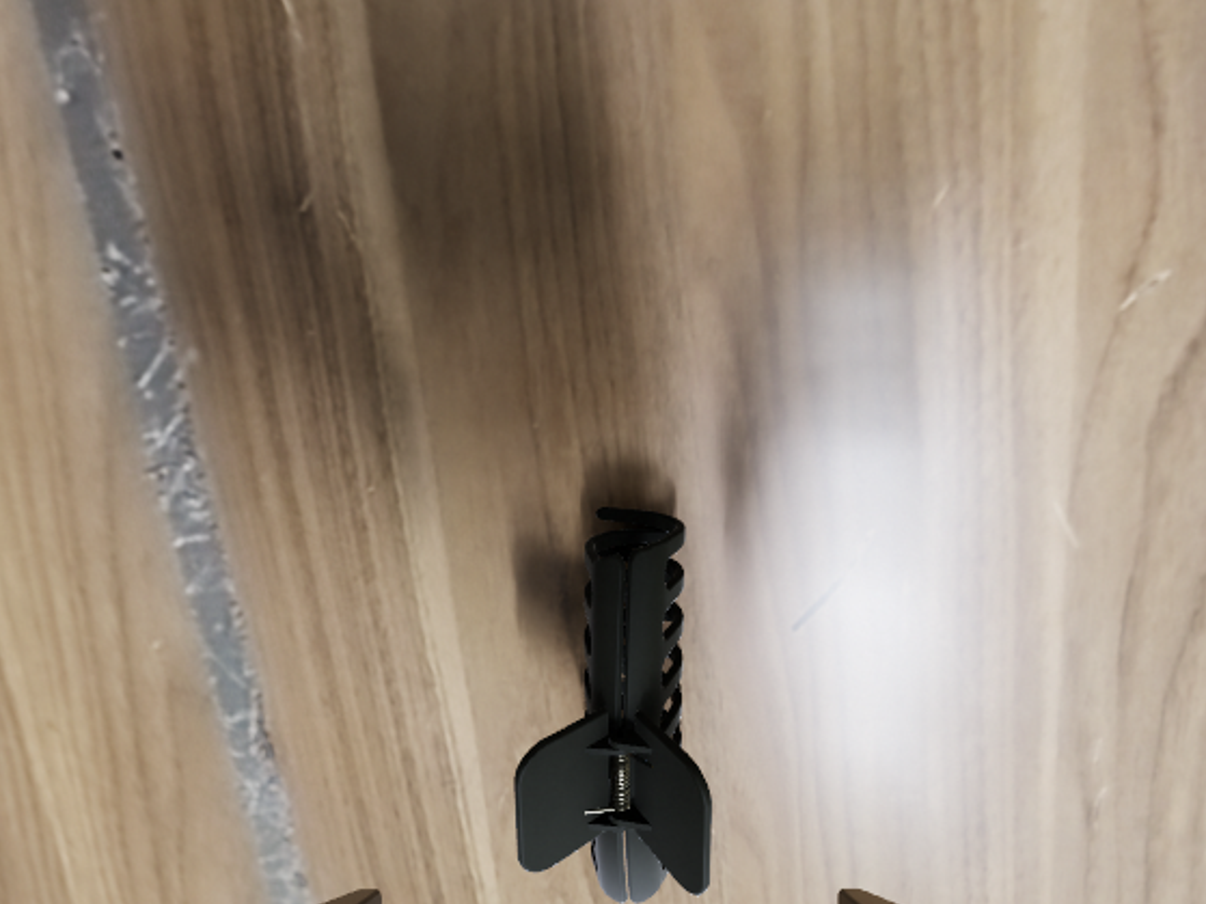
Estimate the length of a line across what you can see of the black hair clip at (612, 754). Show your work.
Real size ≈ 10.7 cm
Opposite edges: (612, 507), (612, 899)
Size in pixels = 899 - 507 = 392 px
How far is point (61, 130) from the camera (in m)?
0.188
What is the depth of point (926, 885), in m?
0.195
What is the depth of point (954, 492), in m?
0.171
